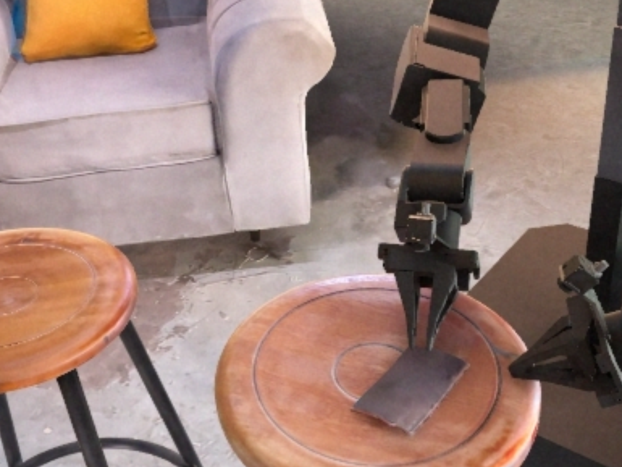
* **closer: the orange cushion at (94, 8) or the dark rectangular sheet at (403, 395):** the dark rectangular sheet
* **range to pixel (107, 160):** 220 centimetres
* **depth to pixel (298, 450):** 88 centimetres
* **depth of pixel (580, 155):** 278 centimetres
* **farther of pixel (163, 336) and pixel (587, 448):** pixel (163, 336)
